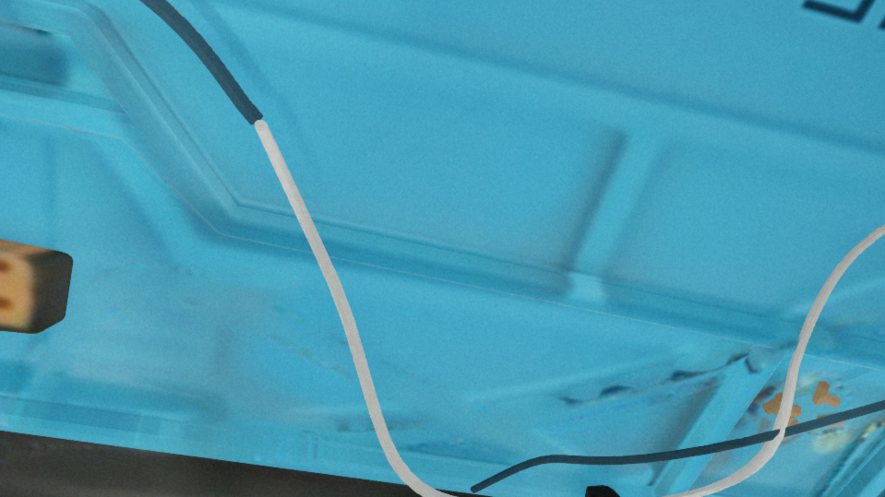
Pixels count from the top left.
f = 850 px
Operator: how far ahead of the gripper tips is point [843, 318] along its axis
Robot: 4.4 centimetres
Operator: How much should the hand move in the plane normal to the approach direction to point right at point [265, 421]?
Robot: Left 3.6 centimetres; down 1.7 centimetres
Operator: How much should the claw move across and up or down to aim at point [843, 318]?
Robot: Right 6.7 centimetres; up 0.5 centimetres
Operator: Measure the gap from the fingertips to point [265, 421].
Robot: 6.1 centimetres
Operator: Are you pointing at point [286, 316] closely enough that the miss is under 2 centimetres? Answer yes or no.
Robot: No
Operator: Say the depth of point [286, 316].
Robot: 14.3 centimetres
